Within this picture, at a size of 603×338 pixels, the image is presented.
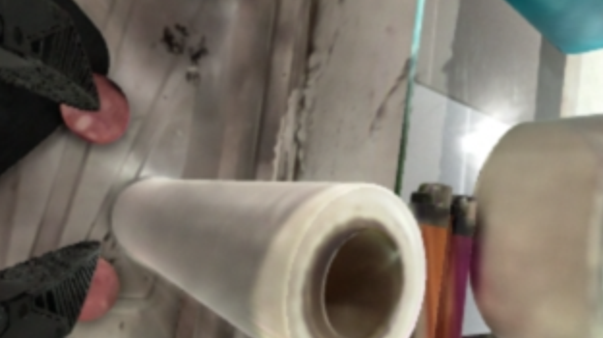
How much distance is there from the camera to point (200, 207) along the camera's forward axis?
151 millimetres

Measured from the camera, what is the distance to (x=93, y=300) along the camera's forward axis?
23.9cm

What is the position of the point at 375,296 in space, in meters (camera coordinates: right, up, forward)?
(0.023, -0.046, 0.131)

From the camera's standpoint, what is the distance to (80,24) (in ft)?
0.796

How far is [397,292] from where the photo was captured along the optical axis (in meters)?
0.126

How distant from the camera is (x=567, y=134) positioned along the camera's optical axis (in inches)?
8.90

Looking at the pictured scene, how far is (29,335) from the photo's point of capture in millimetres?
103

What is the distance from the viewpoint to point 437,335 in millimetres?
194

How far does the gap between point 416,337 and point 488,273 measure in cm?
6.5

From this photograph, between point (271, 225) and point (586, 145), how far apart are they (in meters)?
0.179

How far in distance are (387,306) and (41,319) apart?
0.395 ft

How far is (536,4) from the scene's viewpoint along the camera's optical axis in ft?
0.841

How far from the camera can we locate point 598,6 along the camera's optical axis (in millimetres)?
254

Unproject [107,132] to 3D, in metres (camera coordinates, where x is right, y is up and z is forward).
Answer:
(-0.149, 0.025, 0.250)

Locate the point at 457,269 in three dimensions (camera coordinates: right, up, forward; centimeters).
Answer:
(7.4, -5.4, 20.3)
